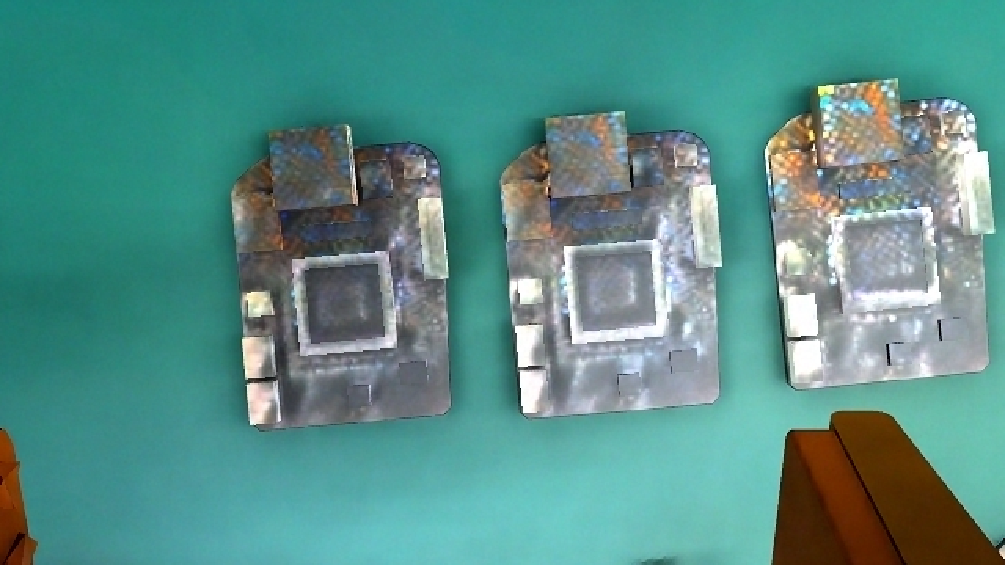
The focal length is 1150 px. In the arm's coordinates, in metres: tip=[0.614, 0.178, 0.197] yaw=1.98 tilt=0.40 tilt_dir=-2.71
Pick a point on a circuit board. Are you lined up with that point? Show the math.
Circuit board: at (877, 316)
Going straight down, the gripper lands at: (474, 354)
Gap right in the picture: about 0.075 m
Gap up in the picture: about 0.008 m
Picture right, in the arm's axes = (cos(yaw), sin(yaw)) = (cos(1.98), sin(1.98)) = (-0.398, 0.917)
Picture up, in the arm's axes = (-sin(yaw), cos(yaw)) = (-0.917, -0.398)
Move = gap right * picture right + gap up * picture up = 0.075 * (-0.398, 0.917) + 0.008 * (-0.917, -0.398) = (-0.037, 0.066) m
Goal = tip + move = (0.614, 0.178) + (-0.037, 0.066) = (0.577, 0.244) m
Length of the move = sqrt((-0.037)^2 + 0.066^2) = 0.076 m
Lined up (within 0.02 m)? 0.076 >= 0.02, so no
